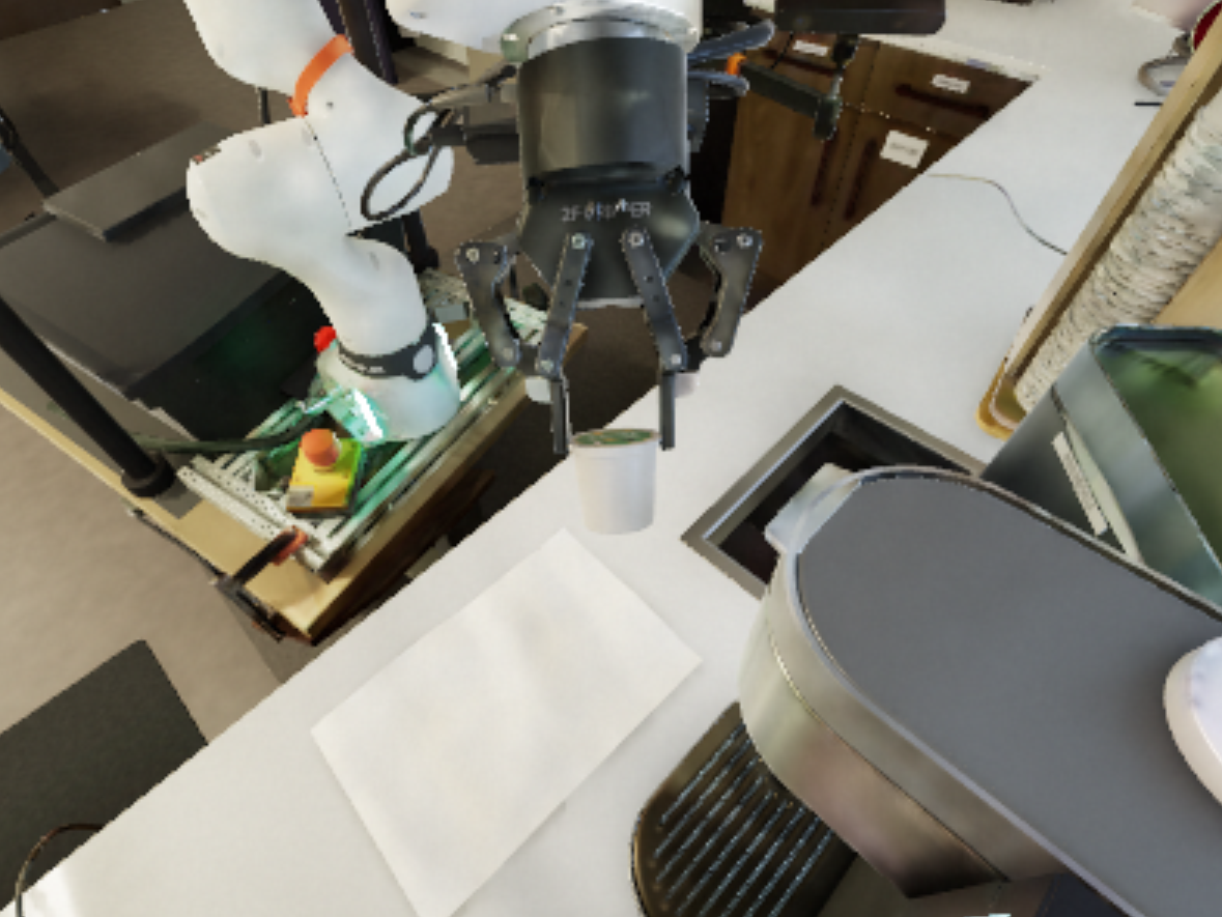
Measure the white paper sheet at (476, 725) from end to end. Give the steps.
Physical span ~ 28.2 cm
Endpoints: (370, 833), (621, 581)
Span in pixels = sqrt((621 - 370)**2 + (833 - 581)**2) = 356 px
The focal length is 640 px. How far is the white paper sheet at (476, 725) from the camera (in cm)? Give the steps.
Distance from the camera = focal length * physical span / span in pixels = 640 * 28.2 / 356 = 50.7 cm
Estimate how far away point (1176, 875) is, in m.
0.179
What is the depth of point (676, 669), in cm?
54.5
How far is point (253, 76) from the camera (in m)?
0.588
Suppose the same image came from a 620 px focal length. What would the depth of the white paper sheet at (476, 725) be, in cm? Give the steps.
Distance from the camera = focal length * physical span / span in pixels = 620 * 28.2 / 356 = 49.1 cm
